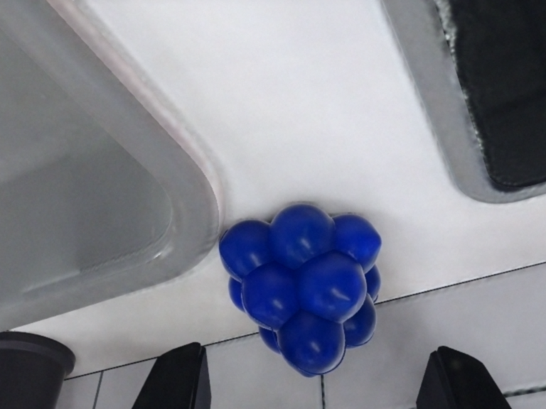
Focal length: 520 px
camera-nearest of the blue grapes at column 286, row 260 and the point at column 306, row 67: The point at column 306, row 67
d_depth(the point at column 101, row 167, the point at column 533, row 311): 0.041 metres
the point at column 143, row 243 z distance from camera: 0.155 metres
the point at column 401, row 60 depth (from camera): 0.104 metres
